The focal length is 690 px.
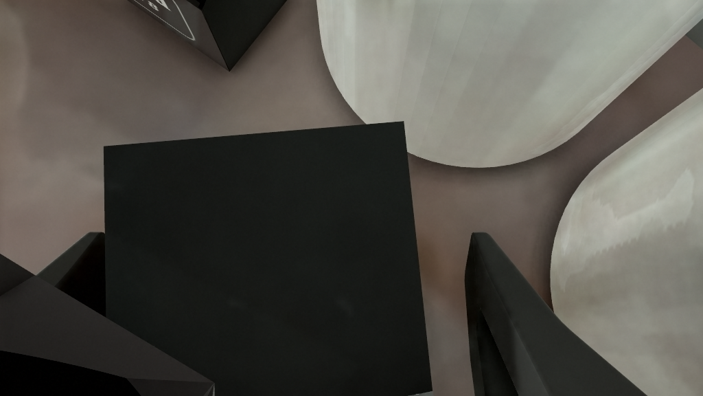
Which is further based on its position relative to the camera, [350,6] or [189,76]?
[189,76]

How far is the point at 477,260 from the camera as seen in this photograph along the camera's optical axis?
128mm

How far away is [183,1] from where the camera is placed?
18.2 centimetres

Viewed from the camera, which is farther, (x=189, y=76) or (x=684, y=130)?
(x=189, y=76)

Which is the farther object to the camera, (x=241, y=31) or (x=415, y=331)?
(x=241, y=31)

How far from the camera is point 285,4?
0.225 m

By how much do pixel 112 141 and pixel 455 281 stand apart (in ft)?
0.376

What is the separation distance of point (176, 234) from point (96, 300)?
0.117 ft

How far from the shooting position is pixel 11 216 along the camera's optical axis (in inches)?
8.31

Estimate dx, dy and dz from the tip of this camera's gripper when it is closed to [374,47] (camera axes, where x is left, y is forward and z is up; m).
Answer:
(-0.017, 0.015, 0.045)

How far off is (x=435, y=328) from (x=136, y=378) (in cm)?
19.3

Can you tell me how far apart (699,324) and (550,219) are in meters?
0.094

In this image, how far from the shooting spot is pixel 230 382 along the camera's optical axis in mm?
101

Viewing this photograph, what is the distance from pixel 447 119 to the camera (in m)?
0.169

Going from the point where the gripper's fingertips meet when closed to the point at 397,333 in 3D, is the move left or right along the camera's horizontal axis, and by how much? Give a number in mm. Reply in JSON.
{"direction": "right", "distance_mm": 19}

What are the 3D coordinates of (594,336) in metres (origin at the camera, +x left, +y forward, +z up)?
(-0.060, 0.170, -0.034)

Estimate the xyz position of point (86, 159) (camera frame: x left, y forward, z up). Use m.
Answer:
(0.083, 0.215, 0.012)

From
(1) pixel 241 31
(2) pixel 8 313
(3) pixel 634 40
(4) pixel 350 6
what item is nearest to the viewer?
(2) pixel 8 313

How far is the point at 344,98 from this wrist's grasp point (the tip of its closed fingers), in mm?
84

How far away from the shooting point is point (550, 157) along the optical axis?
8.45 inches

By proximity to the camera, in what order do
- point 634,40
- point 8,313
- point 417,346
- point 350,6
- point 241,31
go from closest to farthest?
point 8,313
point 417,346
point 634,40
point 350,6
point 241,31

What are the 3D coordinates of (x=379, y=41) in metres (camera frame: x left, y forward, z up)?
(-0.006, 0.148, 0.034)

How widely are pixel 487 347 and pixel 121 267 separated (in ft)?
0.217

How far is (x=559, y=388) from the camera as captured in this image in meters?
0.088

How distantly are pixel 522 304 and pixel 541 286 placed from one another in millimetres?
104

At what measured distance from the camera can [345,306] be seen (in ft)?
0.337

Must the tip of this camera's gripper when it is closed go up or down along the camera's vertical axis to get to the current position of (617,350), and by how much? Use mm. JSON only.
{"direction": "down", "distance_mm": 24}
